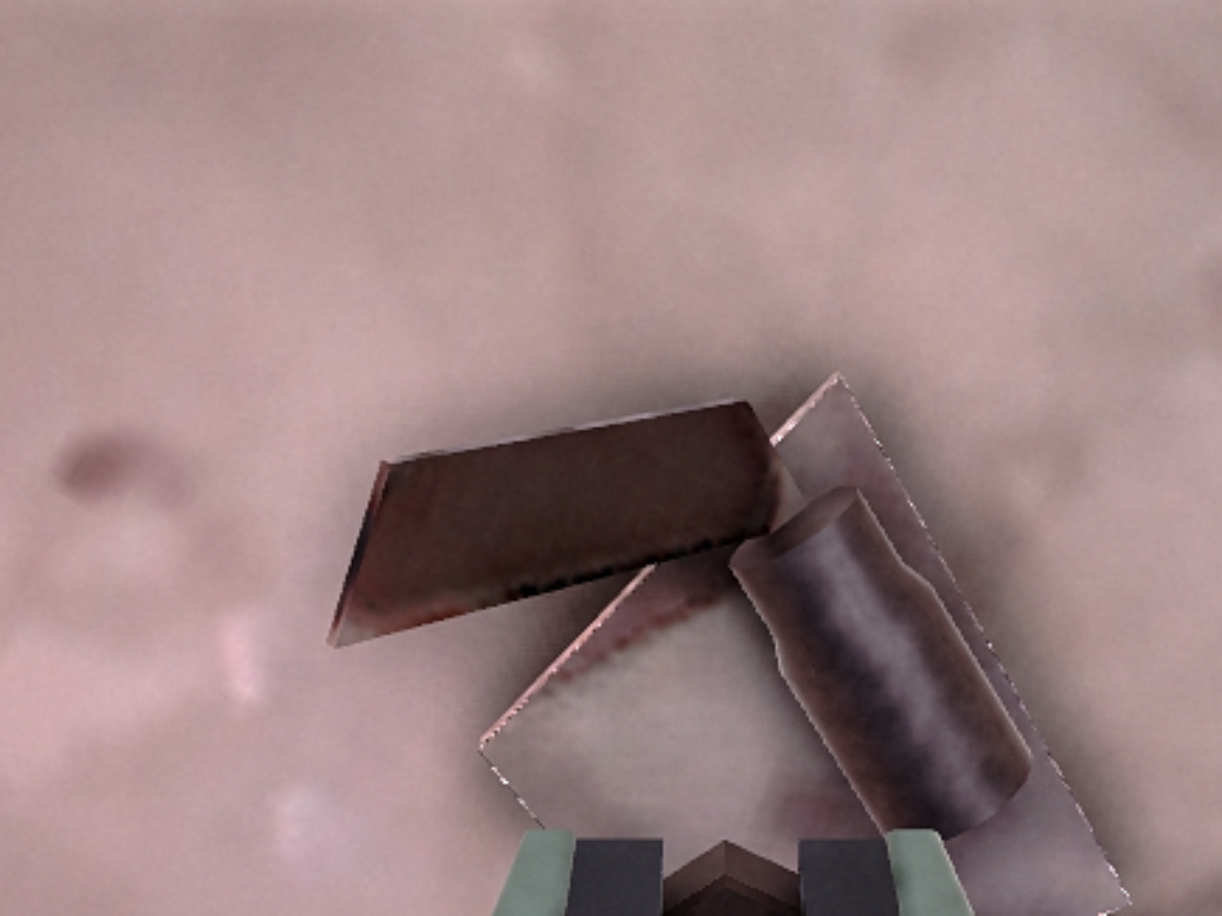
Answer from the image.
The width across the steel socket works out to 0.02 meters.
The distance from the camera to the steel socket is 0.19 meters.
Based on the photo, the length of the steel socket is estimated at 0.04 meters.
